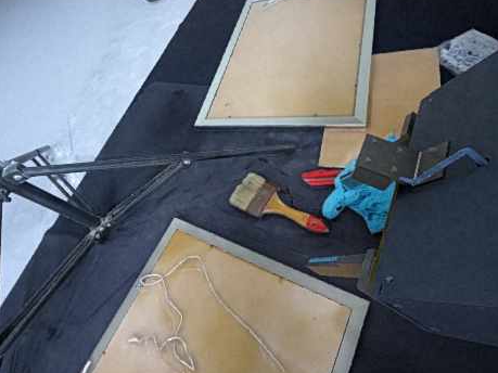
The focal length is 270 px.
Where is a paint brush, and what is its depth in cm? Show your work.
Location: (243, 197)
Endpoints: (236, 185), (328, 231)
Apparent size = √((328 − 236)² + (231 − 185)²) = 103 px
Real size ≈ 20.3 cm
Depth = focal length × real size ÷ apparent size = 270 × 20.3 ÷ 103 = 53.2 cm
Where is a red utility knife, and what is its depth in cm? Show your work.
Location: (326, 177)
Endpoints: (301, 178), (335, 178)
Apparent size = 335 − 301 = 34 px
Real size ≈ 6.4 cm
Depth = focal length × real size ÷ apparent size = 270 × 6.4 ÷ 34 = 50.8 cm
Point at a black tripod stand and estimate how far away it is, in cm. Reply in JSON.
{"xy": [0, 175], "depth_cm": 40.1}
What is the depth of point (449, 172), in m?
0.139
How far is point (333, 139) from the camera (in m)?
0.559
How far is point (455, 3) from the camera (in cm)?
65.4
